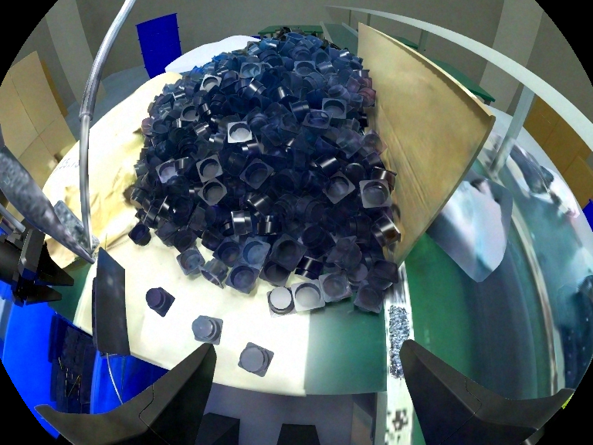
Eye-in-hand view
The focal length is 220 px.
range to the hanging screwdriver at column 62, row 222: 11 centimetres
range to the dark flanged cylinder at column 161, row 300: 30 centimetres
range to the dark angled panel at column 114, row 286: 30 centimetres
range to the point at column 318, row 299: 33 centimetres
